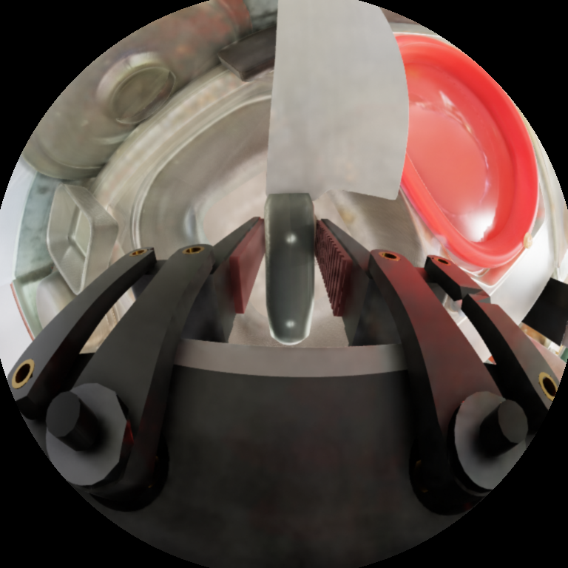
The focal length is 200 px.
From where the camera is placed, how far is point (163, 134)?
165 mm

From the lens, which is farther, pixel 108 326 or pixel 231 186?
pixel 231 186

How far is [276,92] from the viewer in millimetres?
73

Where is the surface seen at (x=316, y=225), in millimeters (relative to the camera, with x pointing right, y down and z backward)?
(20, -35, -117)

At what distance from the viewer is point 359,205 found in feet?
0.998

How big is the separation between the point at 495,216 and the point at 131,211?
56.8cm

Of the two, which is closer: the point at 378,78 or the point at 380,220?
the point at 378,78

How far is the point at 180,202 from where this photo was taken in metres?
0.299

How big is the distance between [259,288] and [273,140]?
308 mm

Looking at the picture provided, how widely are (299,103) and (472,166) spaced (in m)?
0.322

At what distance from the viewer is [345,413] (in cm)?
1.7

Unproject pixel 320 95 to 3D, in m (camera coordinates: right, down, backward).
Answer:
(0.020, -0.101, -0.074)

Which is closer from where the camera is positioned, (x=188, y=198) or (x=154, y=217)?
(x=154, y=217)

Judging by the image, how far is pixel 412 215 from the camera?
194 millimetres

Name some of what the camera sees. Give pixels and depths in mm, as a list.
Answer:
- black handled kitchen cleaver (323, 99): 75 mm
- dark whetstone (249, 65): 111 mm
- small grey container (83, 228): 178 mm

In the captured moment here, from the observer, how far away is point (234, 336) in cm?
34.1

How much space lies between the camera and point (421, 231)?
0.651ft

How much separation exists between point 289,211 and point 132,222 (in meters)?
0.230
